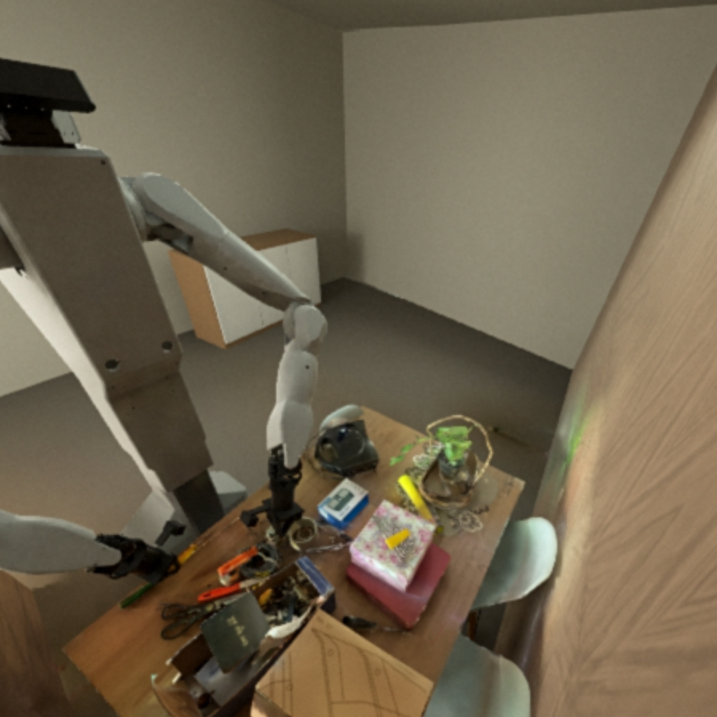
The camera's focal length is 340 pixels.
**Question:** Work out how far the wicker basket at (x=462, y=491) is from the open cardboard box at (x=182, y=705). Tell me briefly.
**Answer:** ~918 millimetres

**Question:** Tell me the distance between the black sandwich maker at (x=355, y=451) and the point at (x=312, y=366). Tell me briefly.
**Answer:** Approximately 422 millimetres.

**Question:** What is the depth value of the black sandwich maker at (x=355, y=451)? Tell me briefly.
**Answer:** Maybe 1228 millimetres.

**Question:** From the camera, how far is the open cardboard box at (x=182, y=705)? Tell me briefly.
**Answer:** Estimated at 638 millimetres.

